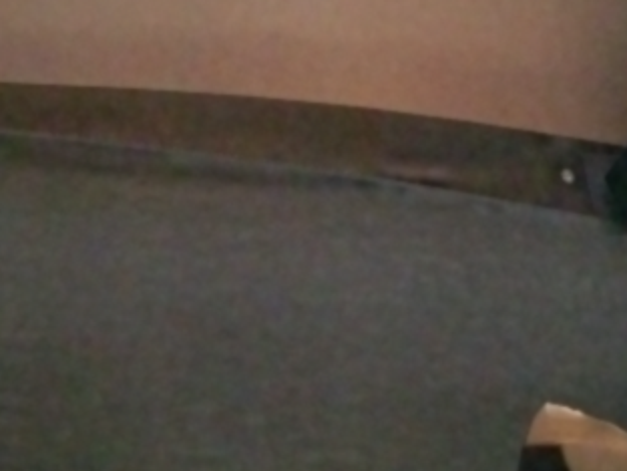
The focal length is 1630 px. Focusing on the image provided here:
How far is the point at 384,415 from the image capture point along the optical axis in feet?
1.579

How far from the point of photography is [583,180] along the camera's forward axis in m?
0.559

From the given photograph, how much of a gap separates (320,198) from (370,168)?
24 millimetres

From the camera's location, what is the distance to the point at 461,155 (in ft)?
1.757

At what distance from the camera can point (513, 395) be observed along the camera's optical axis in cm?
50.8

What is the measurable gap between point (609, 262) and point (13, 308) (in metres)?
0.214

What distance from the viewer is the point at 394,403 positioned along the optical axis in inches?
19.08

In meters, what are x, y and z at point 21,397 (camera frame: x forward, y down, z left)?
(0.425, 0.043, 0.077)

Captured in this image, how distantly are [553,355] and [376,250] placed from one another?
6.9 centimetres

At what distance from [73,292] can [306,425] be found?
0.078 metres

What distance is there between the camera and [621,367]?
1.757 ft

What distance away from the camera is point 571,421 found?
13.3 cm

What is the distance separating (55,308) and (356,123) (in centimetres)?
12.7

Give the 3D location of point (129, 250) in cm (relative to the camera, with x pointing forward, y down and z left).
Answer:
(45.8, 0.4, 5.2)

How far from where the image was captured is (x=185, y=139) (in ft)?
1.585

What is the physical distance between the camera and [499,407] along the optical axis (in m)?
0.504

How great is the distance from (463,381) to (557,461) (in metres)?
0.376

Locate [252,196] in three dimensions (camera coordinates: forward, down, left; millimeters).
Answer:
(486, -12, 18)
